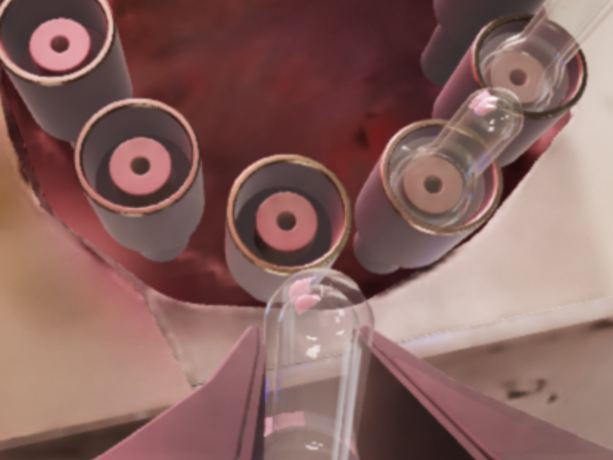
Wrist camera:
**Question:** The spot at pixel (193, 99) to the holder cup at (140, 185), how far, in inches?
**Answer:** Roughly 4.3 inches in a straight line.

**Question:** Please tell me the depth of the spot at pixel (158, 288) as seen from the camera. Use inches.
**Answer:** Roughly 11.3 inches.

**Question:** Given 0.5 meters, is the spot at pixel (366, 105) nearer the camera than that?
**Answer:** yes

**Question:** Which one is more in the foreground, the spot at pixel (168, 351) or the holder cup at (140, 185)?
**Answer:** the holder cup at (140, 185)

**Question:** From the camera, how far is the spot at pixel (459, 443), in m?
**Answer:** 0.063 meters, roughly.

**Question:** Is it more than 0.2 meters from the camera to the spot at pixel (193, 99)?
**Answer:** yes

